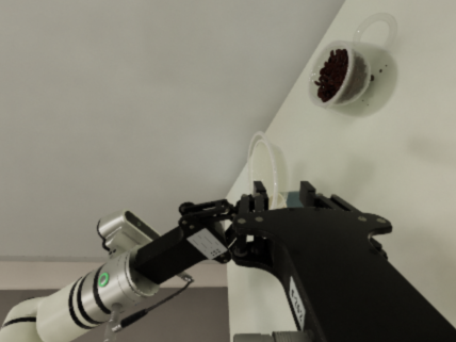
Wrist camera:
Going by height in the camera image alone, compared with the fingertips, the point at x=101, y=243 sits lower.
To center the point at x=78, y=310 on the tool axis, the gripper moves 205 mm left and 148 mm down.
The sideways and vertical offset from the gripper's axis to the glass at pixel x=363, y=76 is 125 mm right and 102 mm up.
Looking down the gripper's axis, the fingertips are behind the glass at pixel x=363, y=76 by 106 mm.
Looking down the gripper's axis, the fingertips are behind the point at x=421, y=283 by 24 mm.
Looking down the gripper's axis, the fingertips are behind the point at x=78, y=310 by 39 mm.
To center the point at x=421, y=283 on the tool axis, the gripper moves 161 mm right and 117 mm down.
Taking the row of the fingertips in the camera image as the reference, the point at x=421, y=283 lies below it.
